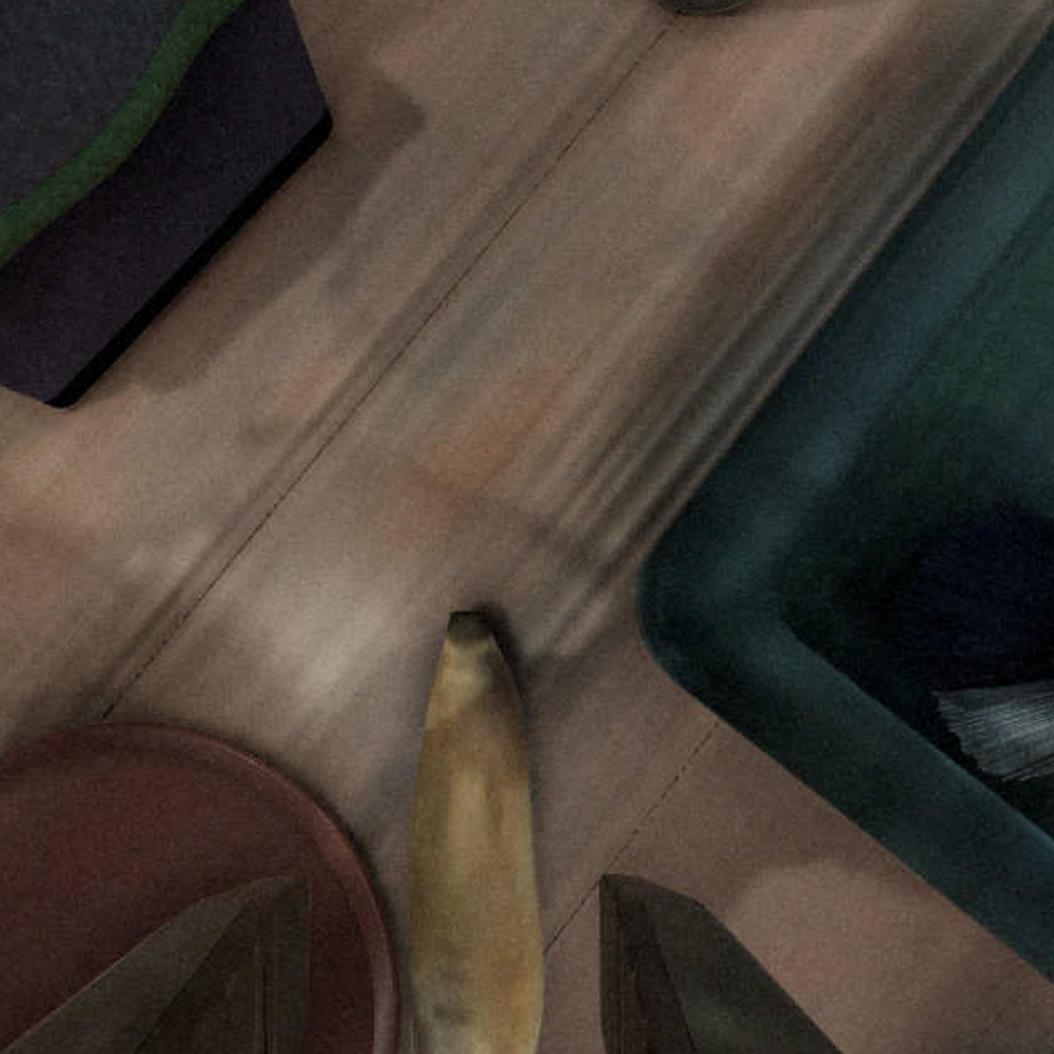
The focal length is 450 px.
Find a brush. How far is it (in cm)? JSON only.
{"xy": [1034, 635], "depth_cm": 10.6}
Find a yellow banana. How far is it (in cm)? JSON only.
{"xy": [461, 1051], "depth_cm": 10.2}
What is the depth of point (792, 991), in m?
0.13
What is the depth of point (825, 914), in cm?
13.3
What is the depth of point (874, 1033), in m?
0.13
